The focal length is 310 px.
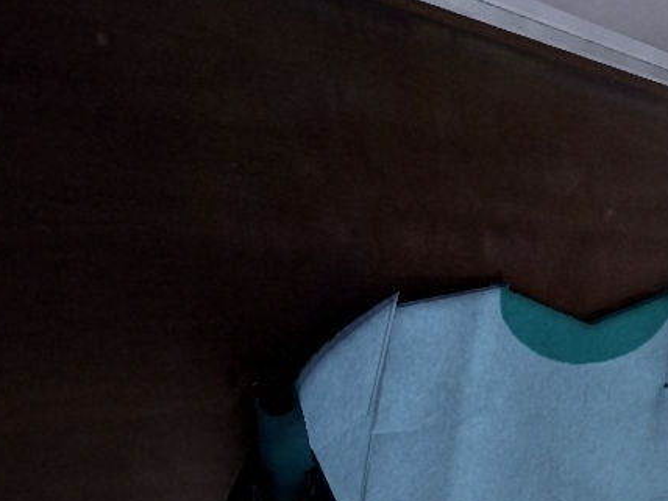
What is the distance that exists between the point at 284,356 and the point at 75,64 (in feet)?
0.43

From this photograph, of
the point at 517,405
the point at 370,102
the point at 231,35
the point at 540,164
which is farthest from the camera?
the point at 540,164

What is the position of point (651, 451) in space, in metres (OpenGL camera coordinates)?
(0.204, -0.137, -0.236)

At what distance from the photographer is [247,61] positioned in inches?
5.12

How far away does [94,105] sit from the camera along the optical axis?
103 millimetres

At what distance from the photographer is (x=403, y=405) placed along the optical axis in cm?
14.3

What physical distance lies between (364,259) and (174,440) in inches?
4.38

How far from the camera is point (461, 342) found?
162mm

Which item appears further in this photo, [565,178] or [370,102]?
[565,178]

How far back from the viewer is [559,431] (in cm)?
19.8

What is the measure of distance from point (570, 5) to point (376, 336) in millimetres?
243

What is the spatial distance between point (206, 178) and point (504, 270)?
0.16 m

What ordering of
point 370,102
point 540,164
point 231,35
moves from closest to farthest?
point 231,35 → point 370,102 → point 540,164

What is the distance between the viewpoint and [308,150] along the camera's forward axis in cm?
14.0

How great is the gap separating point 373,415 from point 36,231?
0.486 feet

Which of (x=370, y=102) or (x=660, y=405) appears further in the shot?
(x=660, y=405)

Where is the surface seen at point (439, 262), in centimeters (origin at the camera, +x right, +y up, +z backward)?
(4.9, -0.9, -16.9)

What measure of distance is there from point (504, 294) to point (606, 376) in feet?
0.33

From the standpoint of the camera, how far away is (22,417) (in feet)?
0.28

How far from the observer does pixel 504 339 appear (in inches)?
7.09

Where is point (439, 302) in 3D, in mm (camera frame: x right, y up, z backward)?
(45, -26, -154)

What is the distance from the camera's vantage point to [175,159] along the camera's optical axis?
115 millimetres

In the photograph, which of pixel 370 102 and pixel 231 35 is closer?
pixel 231 35
